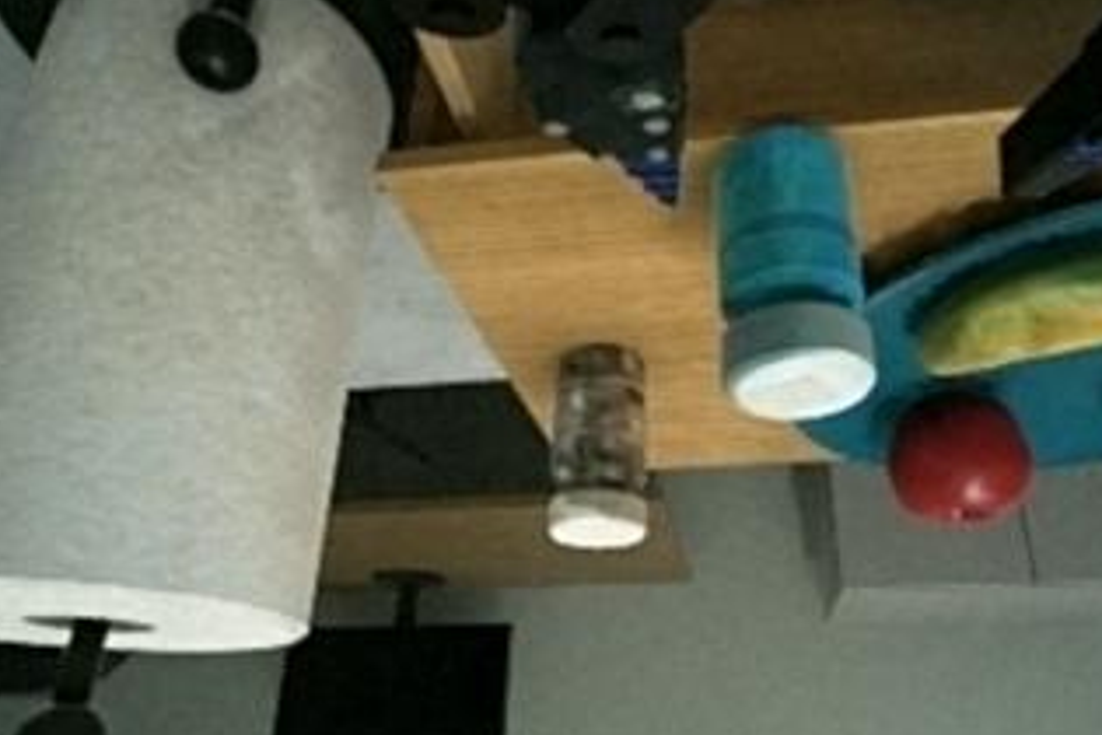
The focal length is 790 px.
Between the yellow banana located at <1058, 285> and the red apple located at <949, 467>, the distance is 0.125 metres.
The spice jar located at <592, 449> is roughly 0.043 metres across.
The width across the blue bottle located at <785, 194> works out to 0.042 metres.
